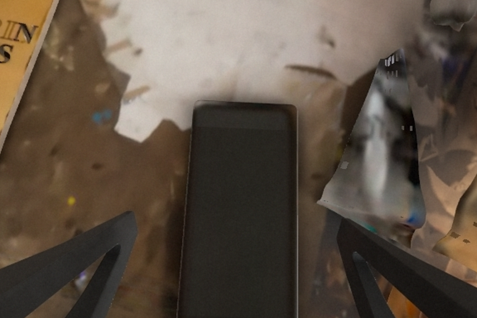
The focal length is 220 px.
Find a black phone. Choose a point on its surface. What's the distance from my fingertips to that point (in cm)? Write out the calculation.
Where the fingertips would meet: at (238, 225), depth ≈ 10.7 cm
Black phone: at (225, 158), depth ≈ 15.7 cm
Ahead = object depth − fingertip depth = 15.7 − 10.7 = 5.0 cm
Right of the fingertips ≈ -1.0 cm
Down from the fingertips ≈ -3.0 cm
Total distance = √(ahead² + right² + down²) = √(5.0² + (-1.0)² + (-3.0)²) = 5.9 cm
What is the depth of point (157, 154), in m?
0.170
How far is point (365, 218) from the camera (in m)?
0.161
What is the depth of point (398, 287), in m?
0.068
